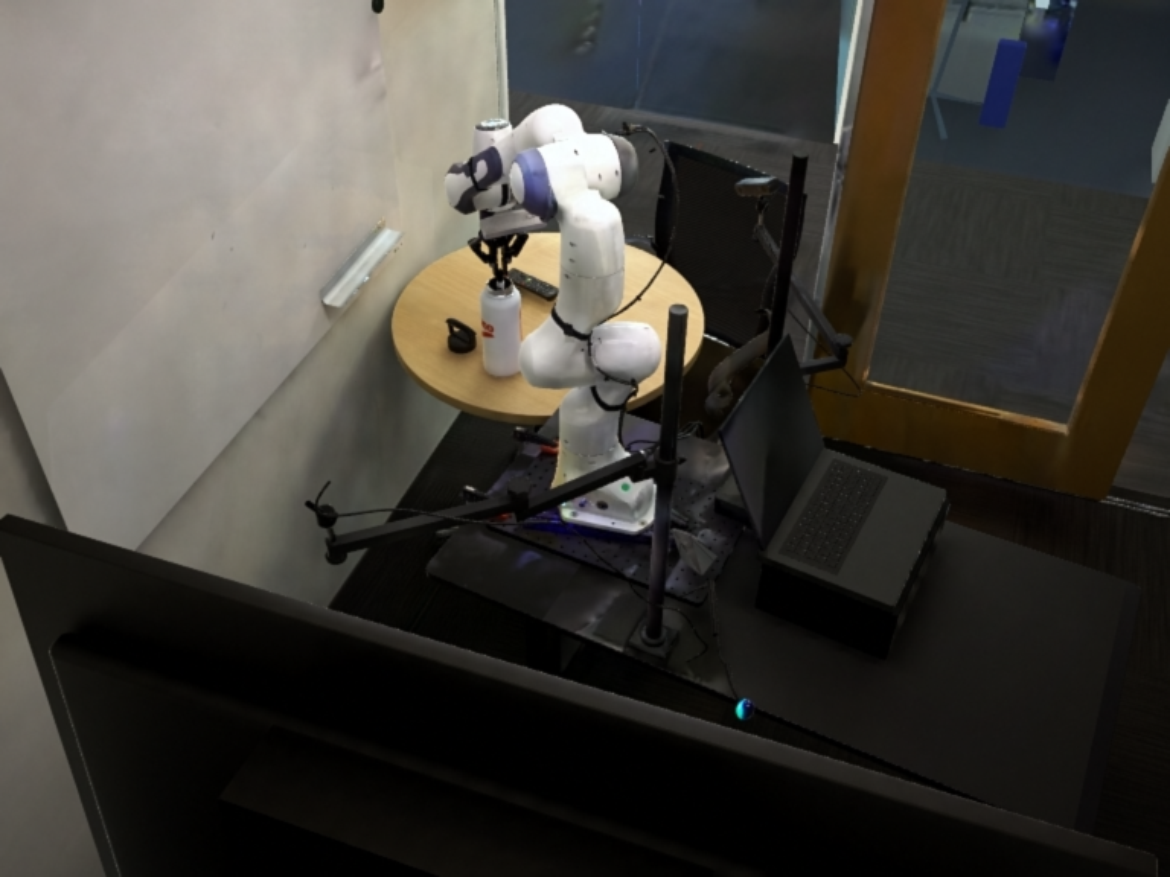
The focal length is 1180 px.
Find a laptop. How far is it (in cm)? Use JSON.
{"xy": [844, 529], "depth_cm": 212.8}
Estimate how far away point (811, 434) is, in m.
2.244
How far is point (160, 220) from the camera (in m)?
1.990
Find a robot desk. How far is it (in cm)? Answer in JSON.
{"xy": [914, 696], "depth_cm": 202.1}
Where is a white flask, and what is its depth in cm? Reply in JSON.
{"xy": [503, 340], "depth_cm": 265.1}
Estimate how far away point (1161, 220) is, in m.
2.803
